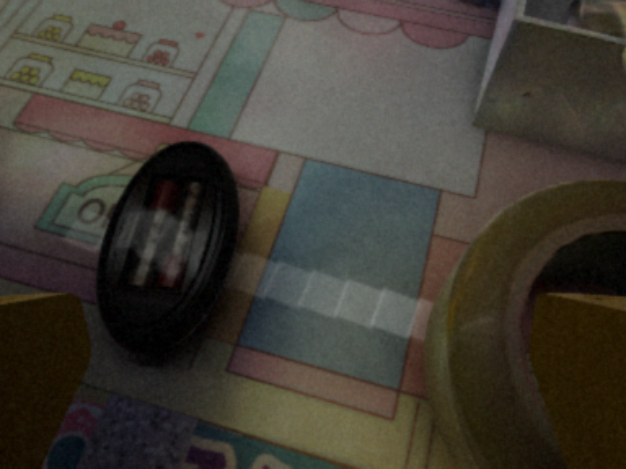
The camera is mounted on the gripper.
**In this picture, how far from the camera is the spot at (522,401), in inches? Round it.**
About 5 inches.

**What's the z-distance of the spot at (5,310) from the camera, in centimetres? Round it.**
About 7 centimetres.

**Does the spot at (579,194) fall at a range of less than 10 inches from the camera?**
Yes.

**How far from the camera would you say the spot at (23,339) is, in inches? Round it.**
About 3 inches.

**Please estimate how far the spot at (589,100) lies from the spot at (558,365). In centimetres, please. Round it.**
About 14 centimetres.

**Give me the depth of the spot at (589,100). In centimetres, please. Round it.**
About 17 centimetres.

